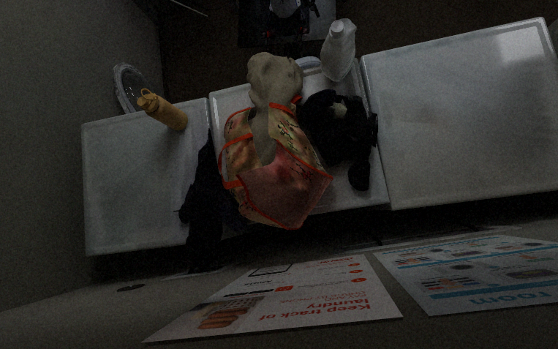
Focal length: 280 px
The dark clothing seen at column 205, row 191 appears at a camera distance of 107 centimetres.
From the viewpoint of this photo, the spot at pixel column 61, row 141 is 148 centimetres away.
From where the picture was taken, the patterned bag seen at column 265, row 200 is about 85 centimetres away.
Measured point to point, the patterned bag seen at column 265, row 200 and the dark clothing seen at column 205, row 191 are 33 centimetres apart.
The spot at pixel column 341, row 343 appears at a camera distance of 35 centimetres.
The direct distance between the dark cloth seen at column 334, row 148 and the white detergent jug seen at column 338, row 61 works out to 32 centimetres.
